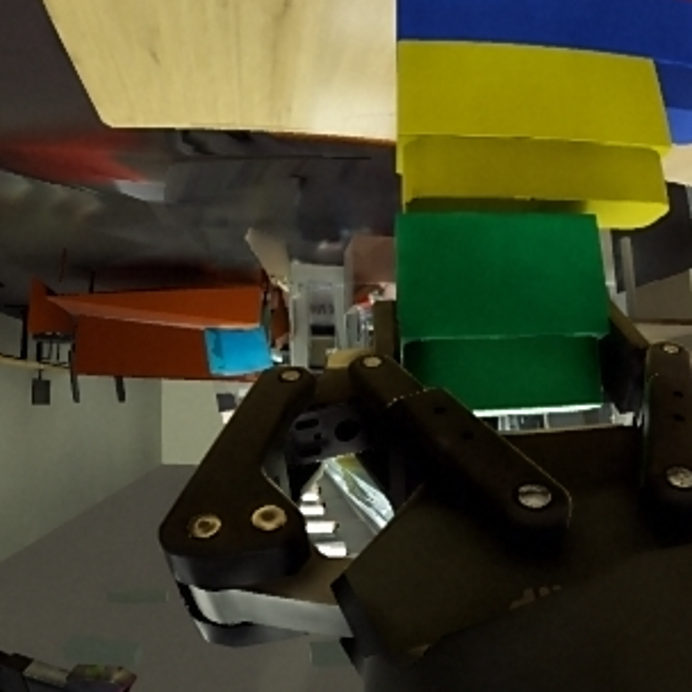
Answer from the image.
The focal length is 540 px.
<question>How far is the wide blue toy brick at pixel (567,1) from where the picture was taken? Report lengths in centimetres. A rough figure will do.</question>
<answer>That's 16 cm.</answer>
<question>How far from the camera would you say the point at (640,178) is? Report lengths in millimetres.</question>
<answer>150 mm, roughly.</answer>
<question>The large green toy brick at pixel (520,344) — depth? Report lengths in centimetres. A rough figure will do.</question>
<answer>About 15 cm.</answer>
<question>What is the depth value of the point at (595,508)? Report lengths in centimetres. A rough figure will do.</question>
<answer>About 8 cm.</answer>
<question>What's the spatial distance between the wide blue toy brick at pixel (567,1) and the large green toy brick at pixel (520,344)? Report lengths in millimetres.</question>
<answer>It's about 131 mm.</answer>
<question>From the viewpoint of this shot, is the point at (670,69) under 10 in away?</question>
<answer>Yes.</answer>
